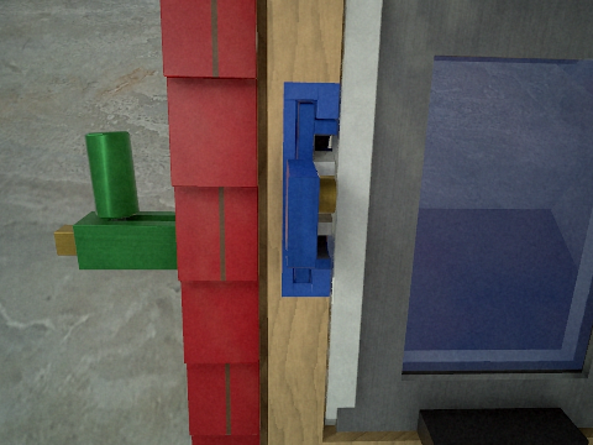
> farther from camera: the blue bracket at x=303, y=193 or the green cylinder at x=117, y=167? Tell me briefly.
The farther one is the green cylinder.
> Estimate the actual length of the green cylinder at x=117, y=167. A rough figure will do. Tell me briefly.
About 0.03 m, I think.
